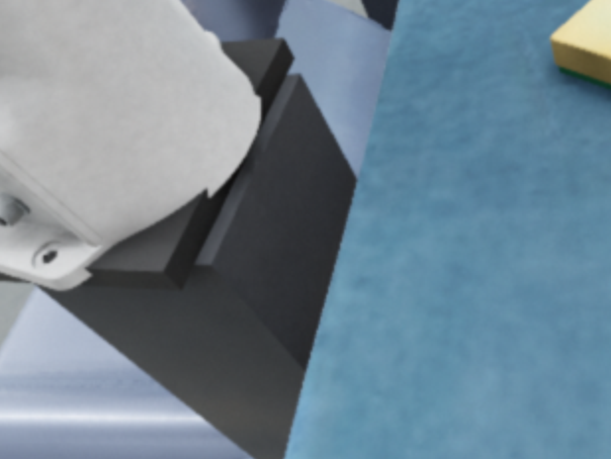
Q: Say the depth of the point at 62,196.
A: 14.5 inches
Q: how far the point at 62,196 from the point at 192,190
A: 2.3 inches
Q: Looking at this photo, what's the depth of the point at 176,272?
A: 14.8 inches
